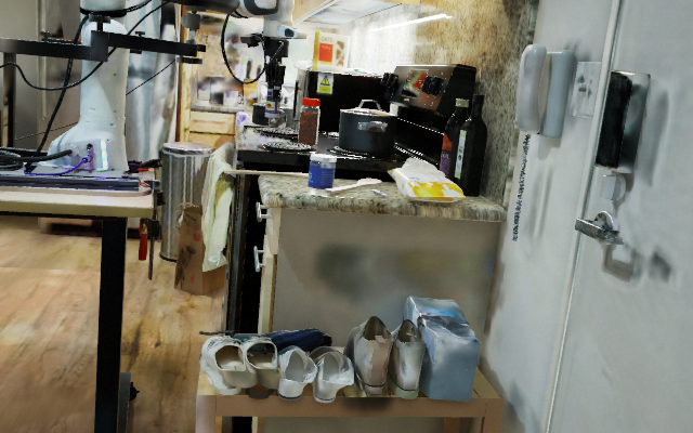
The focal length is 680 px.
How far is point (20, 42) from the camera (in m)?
1.14
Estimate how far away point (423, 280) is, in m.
1.78
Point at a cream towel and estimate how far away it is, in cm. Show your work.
Location: (220, 230)
Edges: (212, 269), (223, 159)
Apparent size = sqrt((223 - 212)**2 + (269 - 159)**2) = 111 px
True size ~ 33.0 cm
Depth = focal length * true size / apparent size = 680 * 33.0 / 111 = 202.2 cm
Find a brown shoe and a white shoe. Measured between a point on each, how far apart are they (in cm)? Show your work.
Brown shoe: pixel (373, 369), depth ~ 149.4 cm
White shoe: pixel (332, 371), depth ~ 158.0 cm
Difference across the image ~ 9.3 cm
Depth difference = 158.0 - 149.4 = 8.6 cm
Straight-line distance = sqrt(difference across the image**2 + depth difference**2) = sqrt(9.3**2 + 8.6**2) = 12.7 cm
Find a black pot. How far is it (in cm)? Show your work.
Location: (380, 132)
Edges: (339, 131), (395, 136)
Apparent size = sqrt((395 - 339)**2 + (136 - 131)**2) = 56 px
True size ~ 16.9 cm
Depth = focal length * true size / apparent size = 680 * 16.9 / 56 = 205.2 cm
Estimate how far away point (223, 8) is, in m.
1.34
